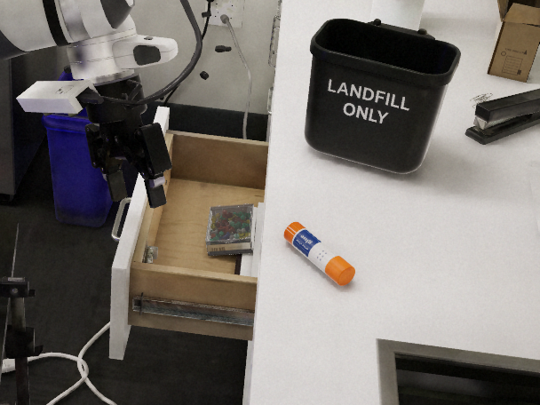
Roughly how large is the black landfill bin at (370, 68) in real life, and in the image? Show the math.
Actual size ≈ 20.1 cm
Edges: (355, 162), (392, 24)
Apparent size = √((392 - 355)² + (162 - 24)²) = 143 px
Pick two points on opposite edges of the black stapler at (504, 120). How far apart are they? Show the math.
Actual size ≈ 5.9 cm
Edges: (499, 98), (508, 135)
Apparent size = √((508 - 499)² + (135 - 98)²) = 38 px
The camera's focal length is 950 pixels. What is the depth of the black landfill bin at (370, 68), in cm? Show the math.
Depth = focal length · actual size / apparent size = 950 · 20.1 / 143 = 133.5 cm
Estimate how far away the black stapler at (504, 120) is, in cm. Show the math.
Depth = focal length · actual size / apparent size = 950 · 5.9 / 38 = 147.5 cm
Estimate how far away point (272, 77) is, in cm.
294.0
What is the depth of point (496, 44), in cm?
158.9
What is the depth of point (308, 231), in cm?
115.5
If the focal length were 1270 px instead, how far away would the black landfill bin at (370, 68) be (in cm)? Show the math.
Depth = focal length · actual size / apparent size = 1270 · 20.1 / 143 = 178.5 cm
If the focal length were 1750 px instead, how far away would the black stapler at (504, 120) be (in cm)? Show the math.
Depth = focal length · actual size / apparent size = 1750 · 5.9 / 38 = 271.7 cm
